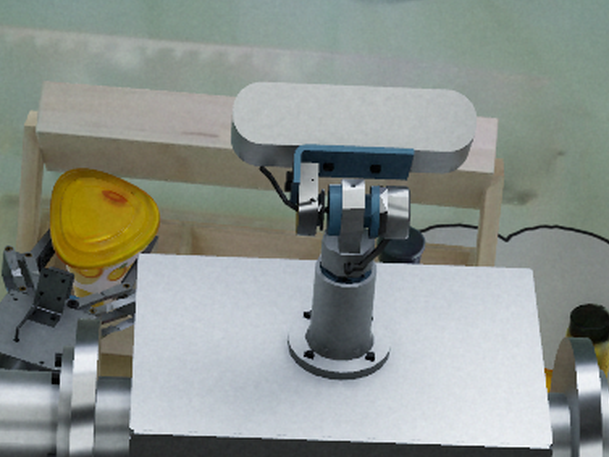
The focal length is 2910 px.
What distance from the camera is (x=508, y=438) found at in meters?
1.857

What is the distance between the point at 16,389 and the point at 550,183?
35.85 inches

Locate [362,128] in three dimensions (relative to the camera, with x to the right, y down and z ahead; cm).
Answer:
(3.7, -6.3, 184.3)

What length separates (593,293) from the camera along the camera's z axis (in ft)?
9.262

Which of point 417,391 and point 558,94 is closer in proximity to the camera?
point 417,391

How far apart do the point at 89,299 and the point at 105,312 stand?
0.77 inches

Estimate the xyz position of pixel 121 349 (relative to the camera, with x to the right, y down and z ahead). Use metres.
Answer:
(-0.163, 0.108, 2.606)

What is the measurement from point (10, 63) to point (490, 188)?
474 mm

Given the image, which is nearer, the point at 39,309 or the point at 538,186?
the point at 39,309

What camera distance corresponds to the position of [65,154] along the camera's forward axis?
2590 mm

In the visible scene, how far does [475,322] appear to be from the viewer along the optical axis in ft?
6.381

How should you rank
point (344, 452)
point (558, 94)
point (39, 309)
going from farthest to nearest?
point (558, 94)
point (39, 309)
point (344, 452)

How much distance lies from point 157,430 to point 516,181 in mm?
951

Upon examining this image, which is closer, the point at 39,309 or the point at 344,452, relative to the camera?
the point at 344,452

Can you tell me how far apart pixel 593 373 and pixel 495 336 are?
7.0 centimetres

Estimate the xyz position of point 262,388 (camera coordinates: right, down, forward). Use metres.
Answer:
(-0.027, 0.103, 1.880)

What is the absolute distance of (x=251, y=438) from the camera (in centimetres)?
184.4

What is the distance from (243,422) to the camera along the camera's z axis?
1853 millimetres

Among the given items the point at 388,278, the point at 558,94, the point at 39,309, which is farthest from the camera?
the point at 558,94

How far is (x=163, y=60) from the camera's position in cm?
269.0

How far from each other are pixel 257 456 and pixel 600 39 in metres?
0.887

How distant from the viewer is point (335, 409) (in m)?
1.868

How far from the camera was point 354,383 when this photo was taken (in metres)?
1.889
